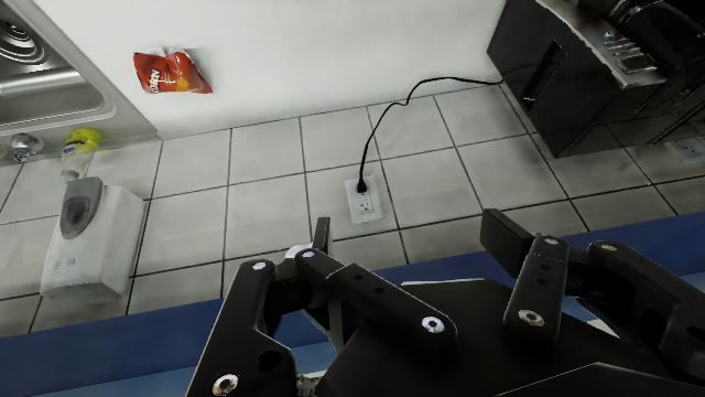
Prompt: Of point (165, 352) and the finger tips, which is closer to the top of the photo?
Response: The finger tips are closer to the top edge than point (165, 352).

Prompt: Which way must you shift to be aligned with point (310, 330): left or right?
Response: Left, that's it.

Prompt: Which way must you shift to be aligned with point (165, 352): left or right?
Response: Left, that's it.

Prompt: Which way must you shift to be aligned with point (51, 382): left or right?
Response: Left, that's it.

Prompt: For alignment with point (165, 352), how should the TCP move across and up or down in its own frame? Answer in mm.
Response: Move 190 millimeters to the left and 137 millimeters down.

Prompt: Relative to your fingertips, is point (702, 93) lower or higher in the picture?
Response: In the picture, point (702, 93) appears higher than the fingertips.

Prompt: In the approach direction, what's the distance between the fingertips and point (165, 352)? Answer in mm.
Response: Approximately 33 millimeters.

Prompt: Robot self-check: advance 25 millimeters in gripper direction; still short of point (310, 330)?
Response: yes

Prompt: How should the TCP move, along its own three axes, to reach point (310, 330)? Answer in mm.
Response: In the gripper's frame, the offset from the fingertips to point (310, 330) is 66 millimeters to the left, 120 millimeters down and 36 millimeters forward.

